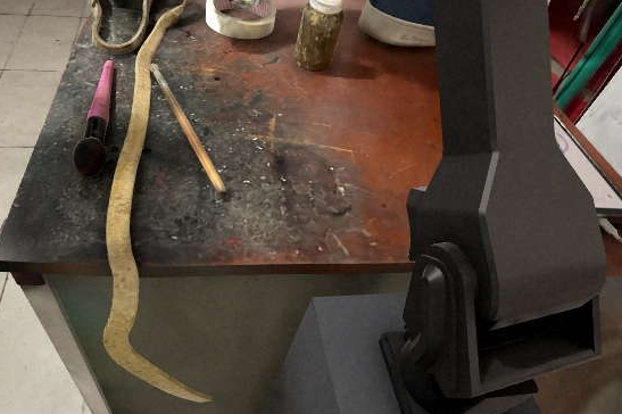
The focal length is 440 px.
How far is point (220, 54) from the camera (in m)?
0.537
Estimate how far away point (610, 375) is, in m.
0.514
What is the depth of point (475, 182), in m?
0.202
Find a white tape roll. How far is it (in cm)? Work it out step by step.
Location: (230, 25)
Endpoints: (205, 11), (275, 21)
Apparent span = sqrt((275 - 205)^2 + (21 - 11)^2) = 71 px
Real span ≈ 9.1 cm
Depth = focal length * real span / apparent span = 440 * 9.1 / 71 = 56.4 cm
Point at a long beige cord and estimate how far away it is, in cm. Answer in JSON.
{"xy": [115, 345], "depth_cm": 31.8}
